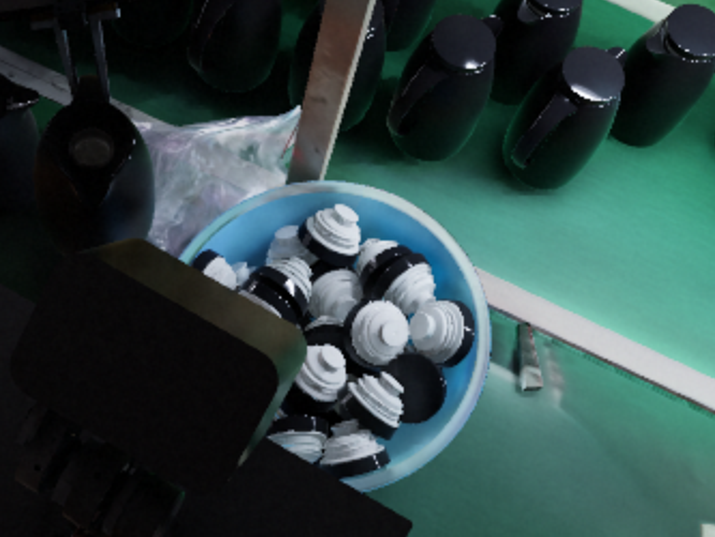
From the lid located at (269, 276), how far is the black kettle located at (237, 20)?
a) 0.22 m
b) 0.34 m
c) 0.15 m
Answer: b
Camera-to-lid located at (269, 276) range?
a) 0.62 m
b) 2.41 m
c) 1.22 m
Answer: c
Depth of the black kettle located at (237, 20) from the viewer?
a) 1.97 m
b) 4.30 m
c) 2.91 m
d) 1.33 m
Answer: d
Guess how far the long bar located at (314, 147) is from the lens.
a) 1.24 m
b) 0.82 m
Answer: a
Between the spot at pixel (436, 409) and the spot at pixel (153, 39), which is further from where the shot was taken?
a) the spot at pixel (153, 39)
b) the spot at pixel (436, 409)
Answer: a
The spot at pixel (497, 78) and the spot at pixel (432, 291): which of them is farther from the lens?
a) the spot at pixel (432, 291)
b) the spot at pixel (497, 78)
Answer: b
